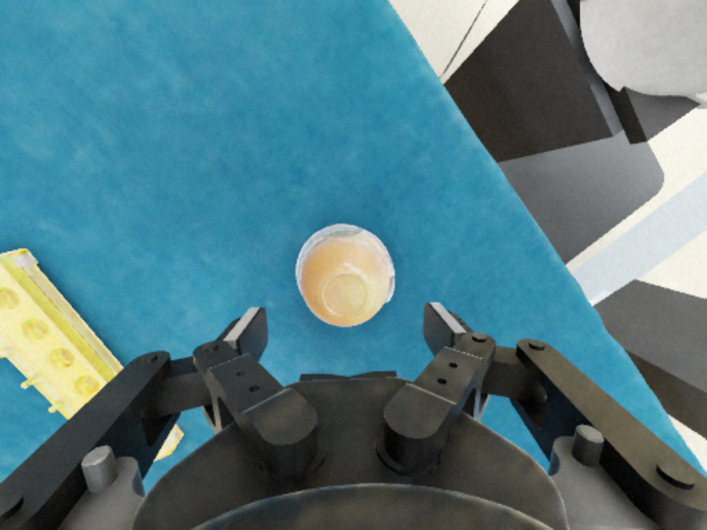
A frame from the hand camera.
Which is closer: the cup located at <345, 279>, the spot at <292, 221>? -> the cup located at <345, 279>
Which is closer: the spot at <261, 399>, the spot at <583, 341>? -> the spot at <261, 399>
Which is closer: the spot at <548, 130>, the spot at <29, 246>? -> the spot at <29, 246>
Which is closer: the spot at <499, 278>, the spot at <250, 126>? -> the spot at <250, 126>
How much distance lies between the spot at <292, 221> and the cup located at <345, 279>, point to point, in centimetres? -> ~8.3 cm
what's the real distance the spot at <499, 278> to the spot at <583, 341>
In centimetres, please. -> ~12.0 cm
Distance between the spot at <261, 399> and the spot at <29, 246> please
In centimetres, please. -> ~31.1 cm
